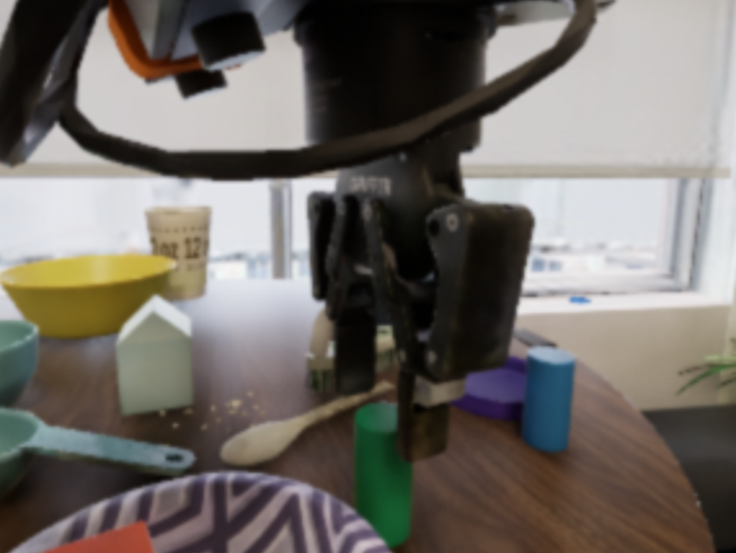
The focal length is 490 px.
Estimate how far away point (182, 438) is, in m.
0.324
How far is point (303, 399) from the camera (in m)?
0.380
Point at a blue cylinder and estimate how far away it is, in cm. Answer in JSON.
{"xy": [551, 414], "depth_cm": 30.5}
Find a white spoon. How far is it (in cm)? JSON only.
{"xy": [280, 438], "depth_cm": 31.2}
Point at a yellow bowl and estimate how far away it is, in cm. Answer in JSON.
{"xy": [73, 301], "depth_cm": 47.4}
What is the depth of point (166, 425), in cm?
34.0
